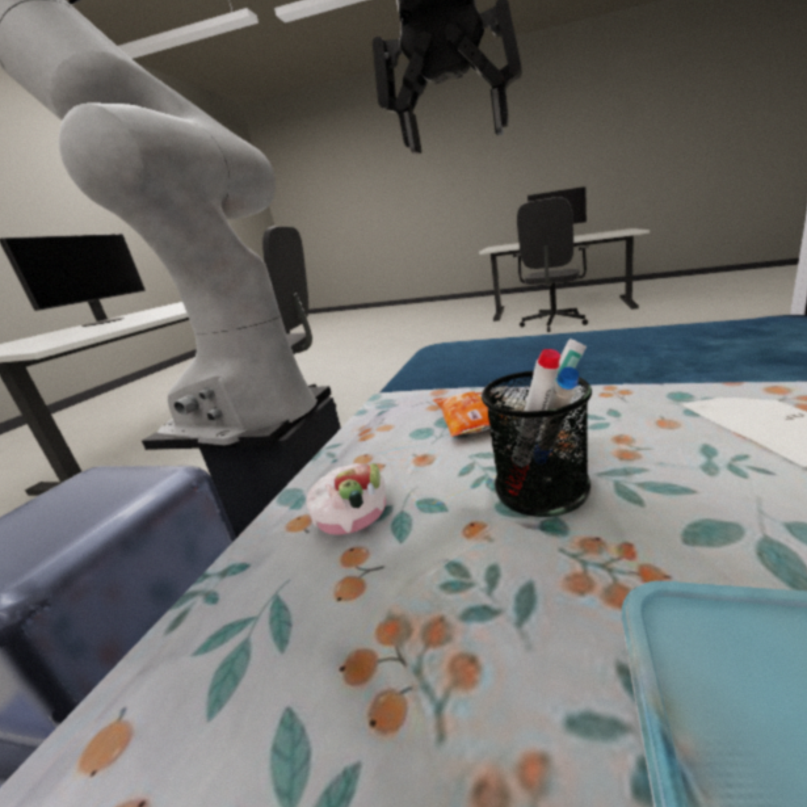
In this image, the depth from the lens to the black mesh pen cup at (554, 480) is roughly 31.5 cm.
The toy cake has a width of 6.7 cm.
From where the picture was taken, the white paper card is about 41.9 cm away.
